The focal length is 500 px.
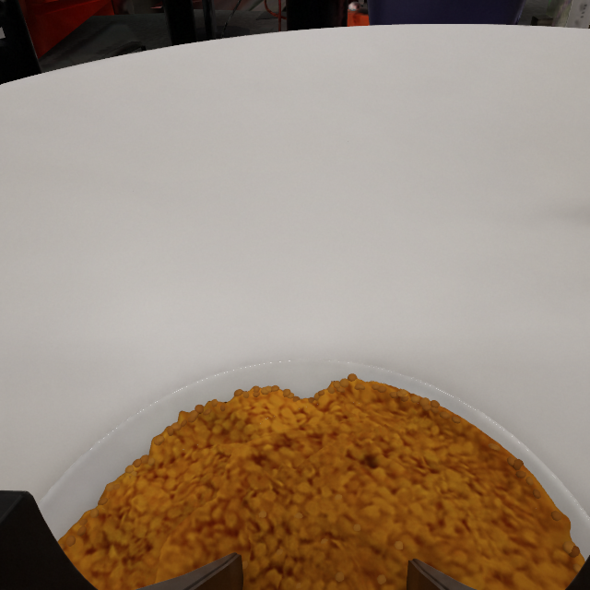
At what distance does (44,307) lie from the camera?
0.907 feet

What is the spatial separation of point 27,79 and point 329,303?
1.854 ft

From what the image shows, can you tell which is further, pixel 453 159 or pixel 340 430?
pixel 453 159

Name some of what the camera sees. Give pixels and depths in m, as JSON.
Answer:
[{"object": "bowl", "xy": [123, 441], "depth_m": 0.186}]

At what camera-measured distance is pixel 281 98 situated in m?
0.52

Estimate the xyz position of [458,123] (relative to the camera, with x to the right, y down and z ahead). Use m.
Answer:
(0.148, -0.154, 0.450)

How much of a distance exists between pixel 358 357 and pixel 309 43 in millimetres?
591

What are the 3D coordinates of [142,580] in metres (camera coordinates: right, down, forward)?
(-0.047, 0.087, 0.152)

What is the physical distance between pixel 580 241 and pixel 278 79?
39.5 centimetres

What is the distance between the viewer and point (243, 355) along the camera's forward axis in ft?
0.79

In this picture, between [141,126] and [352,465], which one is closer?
[352,465]

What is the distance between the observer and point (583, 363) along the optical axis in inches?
8.99

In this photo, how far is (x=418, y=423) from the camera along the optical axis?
0.626 feet

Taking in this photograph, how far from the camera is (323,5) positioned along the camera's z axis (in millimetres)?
1597

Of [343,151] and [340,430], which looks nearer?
[340,430]

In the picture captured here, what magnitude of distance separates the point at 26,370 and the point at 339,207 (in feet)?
0.70

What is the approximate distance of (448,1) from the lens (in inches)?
51.16

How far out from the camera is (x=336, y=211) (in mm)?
342
